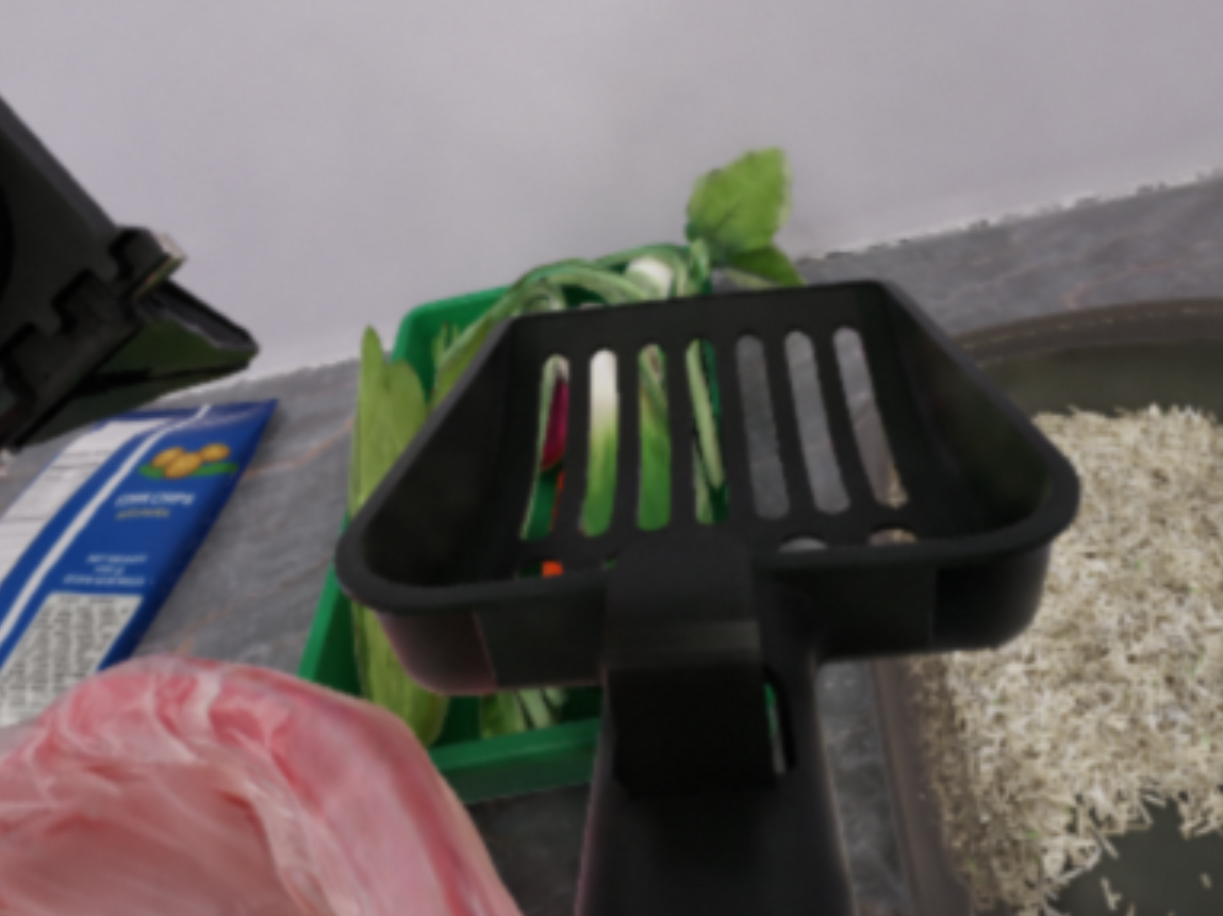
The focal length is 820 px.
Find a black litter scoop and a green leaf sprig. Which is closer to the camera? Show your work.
Black litter scoop: pixel (713, 831), depth ≈ 6.5 cm
Green leaf sprig: pixel (742, 218), depth ≈ 59.5 cm
Compare the depths: 6.5 < 59.5
Closer: black litter scoop
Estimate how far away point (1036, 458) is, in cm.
11.6
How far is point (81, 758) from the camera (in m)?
0.247
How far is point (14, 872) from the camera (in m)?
0.246
